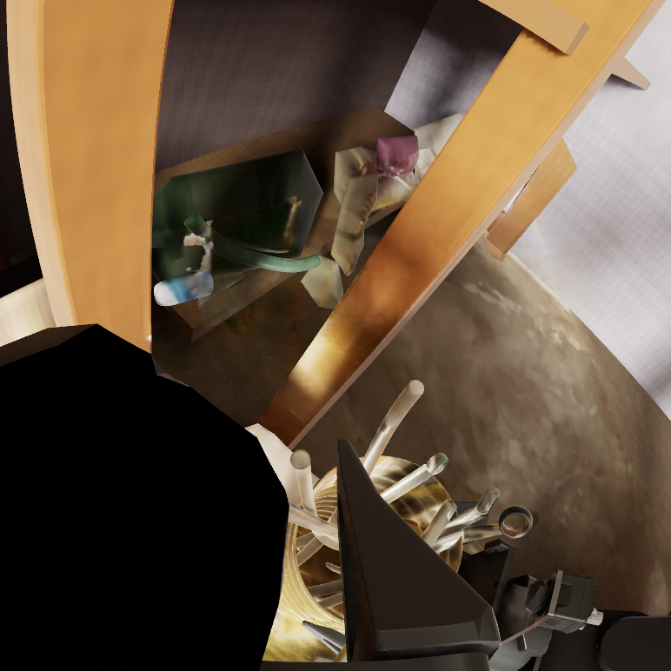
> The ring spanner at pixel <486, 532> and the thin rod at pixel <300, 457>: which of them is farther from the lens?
ring spanner
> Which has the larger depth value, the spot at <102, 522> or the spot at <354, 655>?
spot at <354, 655>
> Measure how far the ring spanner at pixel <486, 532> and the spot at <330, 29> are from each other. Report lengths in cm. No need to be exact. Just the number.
104
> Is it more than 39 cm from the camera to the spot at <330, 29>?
yep
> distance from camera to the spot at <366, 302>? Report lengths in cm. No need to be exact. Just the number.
38
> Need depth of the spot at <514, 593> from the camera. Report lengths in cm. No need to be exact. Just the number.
23
